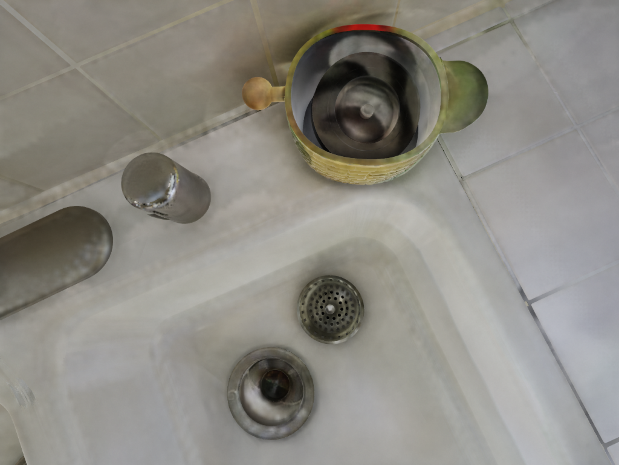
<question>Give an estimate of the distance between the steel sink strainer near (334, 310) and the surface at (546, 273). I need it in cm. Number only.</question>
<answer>23.8</answer>
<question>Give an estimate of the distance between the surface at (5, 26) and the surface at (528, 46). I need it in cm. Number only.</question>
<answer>37.7</answer>
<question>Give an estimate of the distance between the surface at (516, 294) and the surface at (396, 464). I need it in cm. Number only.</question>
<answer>29.3</answer>
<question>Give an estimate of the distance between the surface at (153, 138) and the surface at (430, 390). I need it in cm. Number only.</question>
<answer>42.2</answer>
